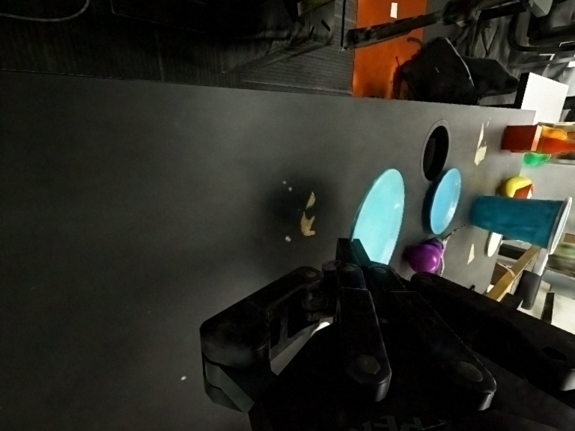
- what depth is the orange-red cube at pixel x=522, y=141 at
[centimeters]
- It's about 50.4 cm away.
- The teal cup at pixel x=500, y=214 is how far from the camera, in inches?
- The depth is 18.6 in.
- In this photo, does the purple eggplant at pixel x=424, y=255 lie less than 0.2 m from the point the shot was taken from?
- No.
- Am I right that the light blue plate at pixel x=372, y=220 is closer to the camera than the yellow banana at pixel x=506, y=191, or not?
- Yes.
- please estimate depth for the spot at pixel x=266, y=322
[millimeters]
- About 88 mm from the camera.
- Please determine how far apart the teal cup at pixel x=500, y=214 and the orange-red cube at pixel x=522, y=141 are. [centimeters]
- That's roughly 15.9 cm.
